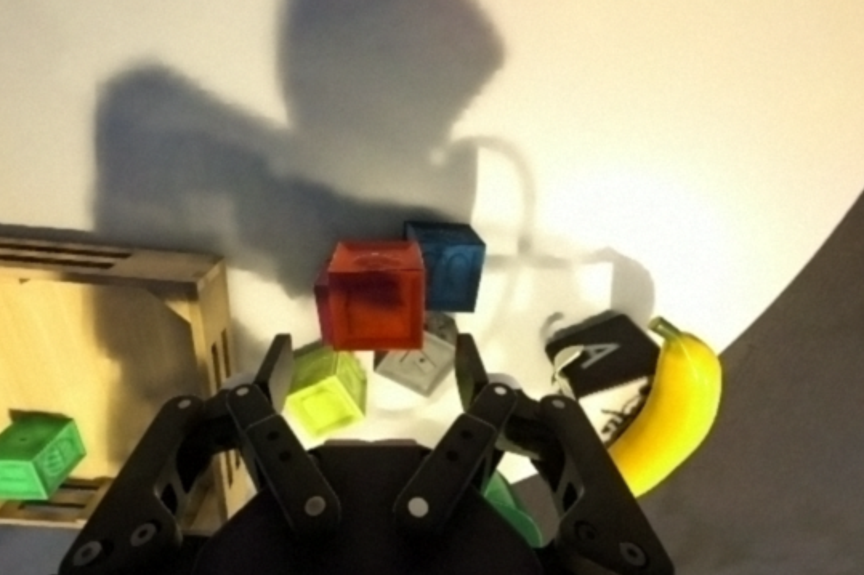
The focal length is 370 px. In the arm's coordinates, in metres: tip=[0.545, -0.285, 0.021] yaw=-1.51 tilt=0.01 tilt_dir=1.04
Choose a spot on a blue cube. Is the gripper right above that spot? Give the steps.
Blue cube: pixel (464, 261)
Where the gripper would land: (375, 312)
Offset right in the image ≈ 0.061 m
Offset up in the image ≈ 0.011 m
Image right, in the arm's axes = (cos(yaw), sin(yaw)) = (cos(-1.51), sin(-1.51)) = (0.061, -0.998)
Image up, in the arm's axes = (-sin(yaw), cos(yaw)) = (0.998, 0.061)
Move = offset right × image right + offset up × image up = 0.061 × (0.061, -0.998) + 0.011 × (0.998, 0.061) = (0.015, -0.060) m
Target = tip + move = (0.545, -0.285) + (0.015, -0.060) = (0.560, -0.345) m
Distance to move = √(0.015² + (-0.060)²) = 0.062 m
Lined up (within 0.02 m)? 0.062 ≥ 0.02, so no
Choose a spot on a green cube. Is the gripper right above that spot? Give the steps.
Green cube: pixel (26, 442)
Where the gripper would land: (375, 312)
Offset right in the image ≈ -0.340 m
Offset up in the image ≈ -0.182 m
Image right, in the arm's axes = (cos(yaw), sin(yaw)) = (cos(-1.51), sin(-1.51)) = (0.061, -0.998)
Image up, in the arm's axes = (-sin(yaw), cos(yaw)) = (0.998, 0.061)
Move = offset right × image right + offset up × image up = -0.340 × (0.061, -0.998) + (-0.182) × (0.998, 0.061) = (-0.202, 0.328) m
Target = tip + move = (0.545, -0.285) + (-0.202, 0.328) = (0.343, 0.043) m
Distance to move = √((-0.202)² + 0.328²) = 0.385 m
Lined up (within 0.02 m)? 0.385 ≥ 0.02, so no
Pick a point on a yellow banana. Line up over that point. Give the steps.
Yellow banana: pixel (686, 402)
Where the gripper would land: (375, 312)
Offset right in the image ≈ 0.207 m
Offset up in the image ≈ -0.071 m
Image right, in the arm's axes = (cos(yaw), sin(yaw)) = (cos(-1.51), sin(-1.51)) = (0.061, -0.998)
Image up, in the arm's axes = (-sin(yaw), cos(yaw)) = (0.998, 0.061)
Move = offset right × image right + offset up × image up = 0.207 × (0.061, -0.998) + (-0.071) × (0.998, 0.061) = (-0.058, -0.211) m
Target = tip + move = (0.545, -0.285) + (-0.058, -0.211) = (0.487, -0.496) m
Distance to move = √((-0.058)² + (-0.211)²) = 0.219 m
Lined up already (within 0.02 m)? 0.219 ≥ 0.02, so no
